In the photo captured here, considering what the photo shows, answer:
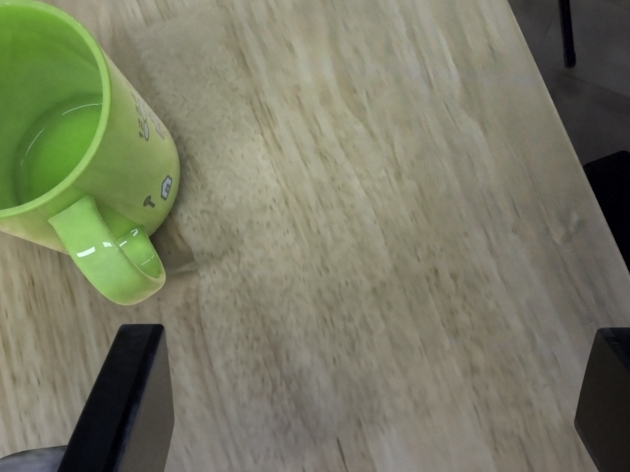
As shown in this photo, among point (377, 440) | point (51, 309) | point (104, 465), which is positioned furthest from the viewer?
point (51, 309)

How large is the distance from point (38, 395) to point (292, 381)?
0.12 m

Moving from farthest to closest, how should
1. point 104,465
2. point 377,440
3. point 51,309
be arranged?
point 51,309 > point 377,440 > point 104,465

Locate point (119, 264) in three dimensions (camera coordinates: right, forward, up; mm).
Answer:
(-73, 243, -11)

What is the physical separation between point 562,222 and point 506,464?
0.370 feet

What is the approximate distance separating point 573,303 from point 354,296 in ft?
0.33

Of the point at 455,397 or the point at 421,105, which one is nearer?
the point at 455,397

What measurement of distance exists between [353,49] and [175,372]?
0.596ft

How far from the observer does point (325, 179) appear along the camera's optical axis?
322 mm

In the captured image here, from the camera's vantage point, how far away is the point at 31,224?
244 mm

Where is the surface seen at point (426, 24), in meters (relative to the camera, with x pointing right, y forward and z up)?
(0.056, 0.334, 0.107)

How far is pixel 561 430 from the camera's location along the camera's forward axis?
0.960ft

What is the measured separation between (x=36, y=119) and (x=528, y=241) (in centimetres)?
24.5

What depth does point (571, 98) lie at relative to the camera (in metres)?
1.04

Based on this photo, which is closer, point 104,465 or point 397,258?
point 104,465

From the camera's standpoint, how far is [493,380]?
299 mm

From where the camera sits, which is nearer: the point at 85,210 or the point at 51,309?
the point at 85,210

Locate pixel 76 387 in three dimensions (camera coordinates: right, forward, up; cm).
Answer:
(-11.4, 31.1, -7.2)

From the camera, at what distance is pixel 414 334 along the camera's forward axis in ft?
1.00

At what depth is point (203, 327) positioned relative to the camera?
1.024ft

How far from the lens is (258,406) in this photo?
11.94 inches

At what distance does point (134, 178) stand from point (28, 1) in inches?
3.00

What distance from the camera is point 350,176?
0.32m
